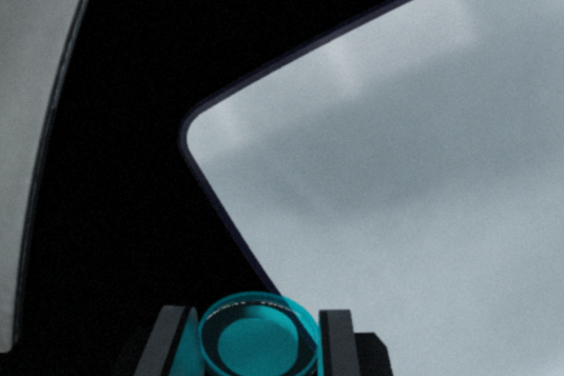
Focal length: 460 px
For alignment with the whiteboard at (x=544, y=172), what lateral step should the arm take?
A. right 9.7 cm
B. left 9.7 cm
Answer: A
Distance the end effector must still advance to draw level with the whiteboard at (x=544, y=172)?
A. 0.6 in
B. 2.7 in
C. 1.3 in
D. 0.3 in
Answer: B
